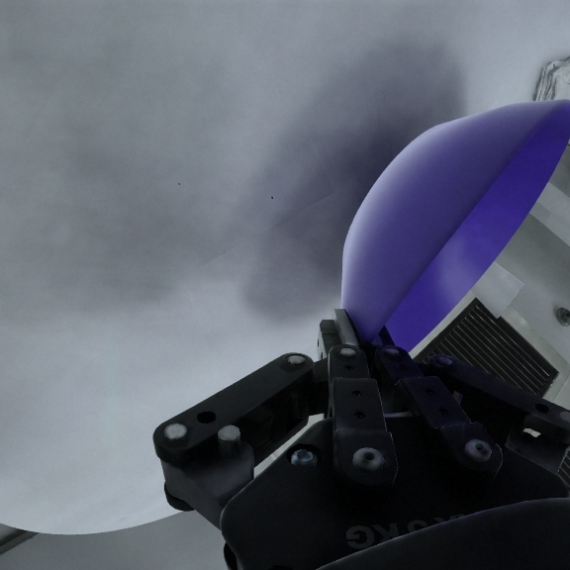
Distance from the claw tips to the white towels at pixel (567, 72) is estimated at 0.40 metres.
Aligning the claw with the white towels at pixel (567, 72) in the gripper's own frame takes 0.29 metres right and 0.20 metres up.
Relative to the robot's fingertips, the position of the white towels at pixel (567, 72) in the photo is higher.
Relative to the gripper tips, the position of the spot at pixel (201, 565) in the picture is lower.
